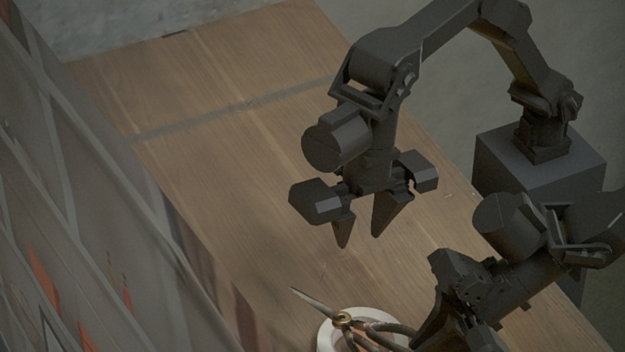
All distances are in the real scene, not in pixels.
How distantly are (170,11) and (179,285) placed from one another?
1518mm

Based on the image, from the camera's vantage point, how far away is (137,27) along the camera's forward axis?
2.366 metres

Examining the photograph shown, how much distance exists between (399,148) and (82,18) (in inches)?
21.53

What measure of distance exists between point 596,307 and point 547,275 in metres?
1.510

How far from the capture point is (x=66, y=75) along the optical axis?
935mm

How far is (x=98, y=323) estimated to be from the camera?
1146mm

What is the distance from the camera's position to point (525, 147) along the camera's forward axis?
2.168 metres

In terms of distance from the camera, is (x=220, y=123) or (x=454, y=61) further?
(x=454, y=61)

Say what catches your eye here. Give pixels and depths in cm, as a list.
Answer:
- scissors [340,319]: 178.2 cm

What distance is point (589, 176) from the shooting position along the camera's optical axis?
217.0cm

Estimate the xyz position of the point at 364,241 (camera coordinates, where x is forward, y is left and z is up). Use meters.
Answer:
(2.036, -0.073, -0.091)

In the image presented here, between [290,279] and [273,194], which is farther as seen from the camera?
[273,194]

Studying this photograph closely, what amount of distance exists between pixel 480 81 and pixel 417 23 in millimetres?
1123

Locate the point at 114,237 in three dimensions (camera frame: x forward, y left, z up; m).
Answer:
(0.994, 0.134, -0.042)

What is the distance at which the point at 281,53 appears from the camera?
2.359m

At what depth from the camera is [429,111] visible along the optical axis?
2.806m

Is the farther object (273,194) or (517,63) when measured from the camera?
(273,194)

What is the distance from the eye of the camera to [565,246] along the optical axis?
1.634 metres
